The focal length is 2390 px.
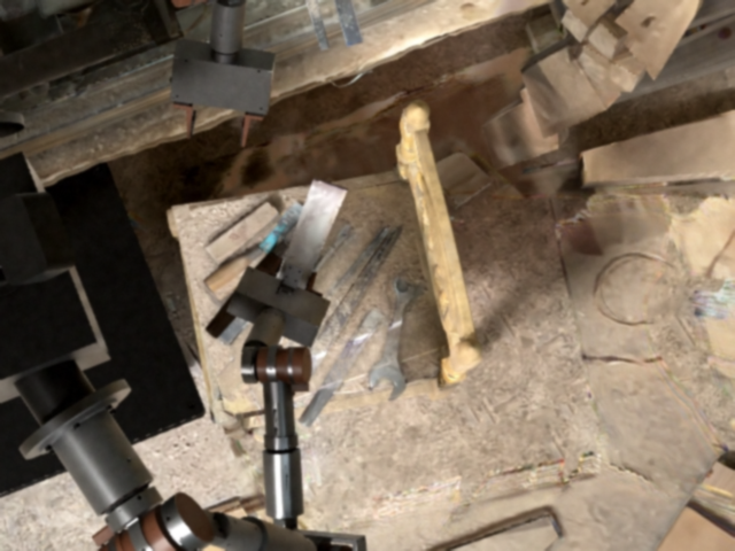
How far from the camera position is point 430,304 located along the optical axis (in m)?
4.012

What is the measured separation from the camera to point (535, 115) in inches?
166.08

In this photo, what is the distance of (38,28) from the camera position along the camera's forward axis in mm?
3745

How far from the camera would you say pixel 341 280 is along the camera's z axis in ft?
13.119

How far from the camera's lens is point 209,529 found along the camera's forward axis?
330.6 cm

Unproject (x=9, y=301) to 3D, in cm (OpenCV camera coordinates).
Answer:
(-48.8, 3.5, 325.0)

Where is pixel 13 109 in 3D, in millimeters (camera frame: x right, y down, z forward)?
(-556, -260, 3742)

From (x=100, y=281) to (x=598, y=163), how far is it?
0.963m

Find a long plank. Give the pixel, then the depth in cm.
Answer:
[714,156], 436.4 cm

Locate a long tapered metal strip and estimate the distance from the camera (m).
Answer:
(323, 346), 3.983 m

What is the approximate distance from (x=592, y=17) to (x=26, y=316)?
126.8 cm

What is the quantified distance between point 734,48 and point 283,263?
3.521 feet

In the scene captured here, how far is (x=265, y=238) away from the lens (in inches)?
157.11

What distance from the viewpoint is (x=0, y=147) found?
380.3 centimetres

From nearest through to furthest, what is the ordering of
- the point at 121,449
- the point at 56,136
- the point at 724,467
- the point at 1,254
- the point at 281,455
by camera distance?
1. the point at 1,254
2. the point at 121,449
3. the point at 281,455
4. the point at 56,136
5. the point at 724,467

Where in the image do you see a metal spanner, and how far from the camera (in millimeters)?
[399, 381], 3984 millimeters

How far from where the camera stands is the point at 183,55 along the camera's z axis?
11.263 ft

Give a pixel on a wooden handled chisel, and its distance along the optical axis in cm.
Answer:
(214, 282), 396.0 cm

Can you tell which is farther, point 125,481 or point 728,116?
point 728,116

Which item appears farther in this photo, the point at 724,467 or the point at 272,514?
the point at 724,467

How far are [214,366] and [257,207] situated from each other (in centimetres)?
27.9
